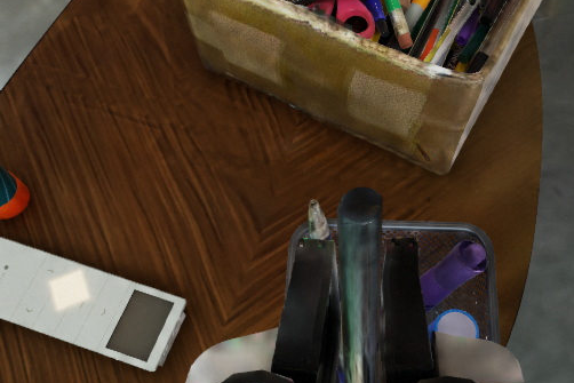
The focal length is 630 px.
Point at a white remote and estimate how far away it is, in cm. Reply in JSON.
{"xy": [108, 305], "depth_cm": 37.1}
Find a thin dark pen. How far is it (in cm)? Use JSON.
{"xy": [363, 365], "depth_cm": 13.4}
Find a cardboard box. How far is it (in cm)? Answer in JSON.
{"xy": [383, 84], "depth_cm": 37.2}
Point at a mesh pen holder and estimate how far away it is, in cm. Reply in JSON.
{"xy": [385, 225], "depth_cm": 30.5}
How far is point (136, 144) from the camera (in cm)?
43.7
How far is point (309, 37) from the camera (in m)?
0.369
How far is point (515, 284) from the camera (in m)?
0.402
